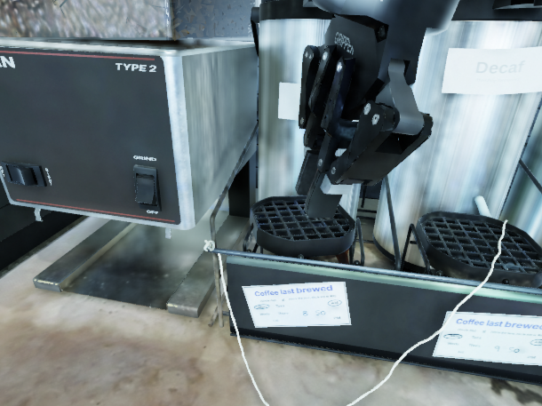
| the point at 300,173 distance to camera (meters) | 0.250 |
| the black airpot rack at pixel 396,313 camera distance (meters) | 0.295 |
| lens-to-drip tray grid at pixel 341,229 distance (meters) | 0.338 |
